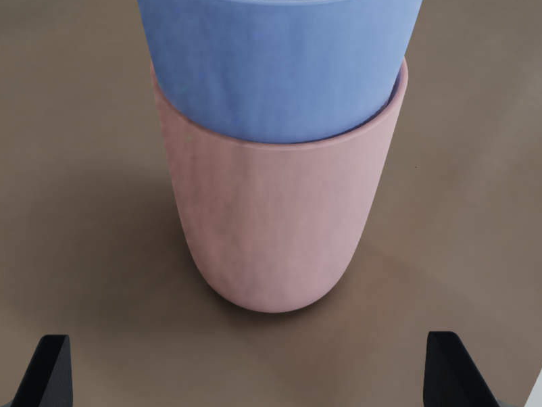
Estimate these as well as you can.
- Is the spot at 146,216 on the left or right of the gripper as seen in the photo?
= left
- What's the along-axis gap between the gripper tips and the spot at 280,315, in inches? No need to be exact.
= 3
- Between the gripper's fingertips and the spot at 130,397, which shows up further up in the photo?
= the gripper's fingertips
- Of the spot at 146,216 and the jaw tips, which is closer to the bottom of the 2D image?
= the jaw tips
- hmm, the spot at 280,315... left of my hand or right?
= right
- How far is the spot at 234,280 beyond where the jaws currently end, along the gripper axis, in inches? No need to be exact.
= 2
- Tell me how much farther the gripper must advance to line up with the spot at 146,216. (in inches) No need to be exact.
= 5
